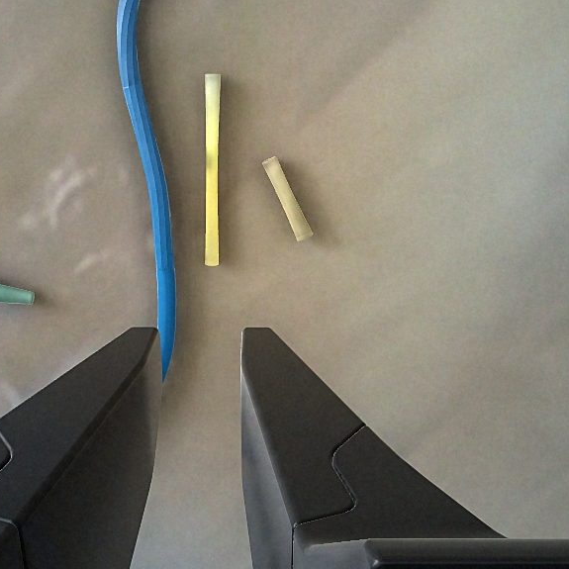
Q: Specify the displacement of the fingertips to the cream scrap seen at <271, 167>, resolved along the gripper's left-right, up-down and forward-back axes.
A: 11 mm to the right; 17 mm up; 41 mm forward.
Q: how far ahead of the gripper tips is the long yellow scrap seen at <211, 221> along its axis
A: 39 mm.
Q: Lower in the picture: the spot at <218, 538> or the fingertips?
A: The spot at <218, 538>.
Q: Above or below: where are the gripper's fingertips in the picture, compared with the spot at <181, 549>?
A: Above.
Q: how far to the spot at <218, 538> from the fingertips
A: 68 mm.
